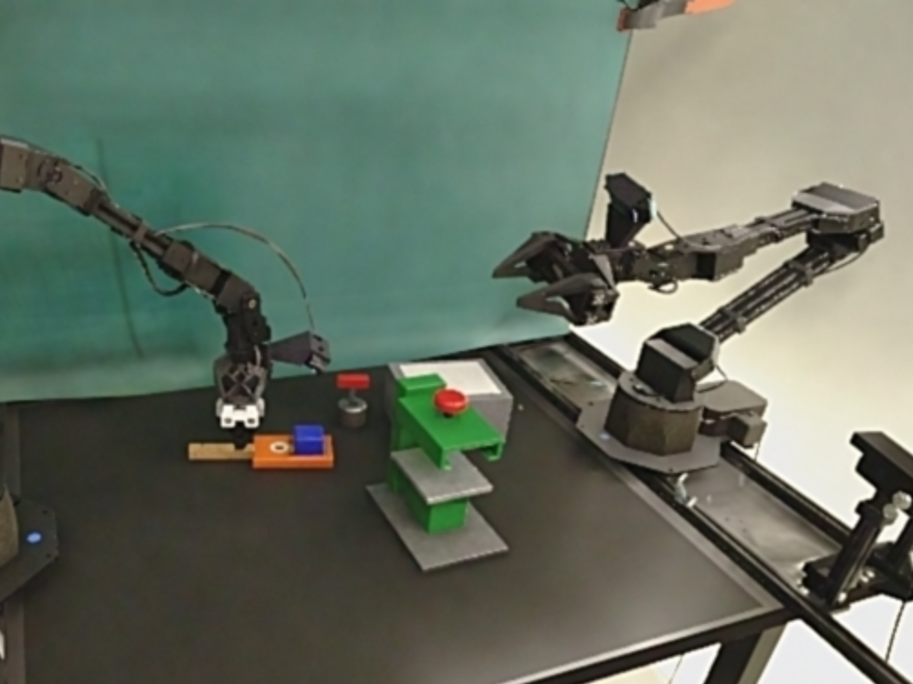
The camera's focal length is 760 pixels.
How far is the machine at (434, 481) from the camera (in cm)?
94.1
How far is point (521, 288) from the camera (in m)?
1.42
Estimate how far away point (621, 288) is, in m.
1.68
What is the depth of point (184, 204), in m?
1.12
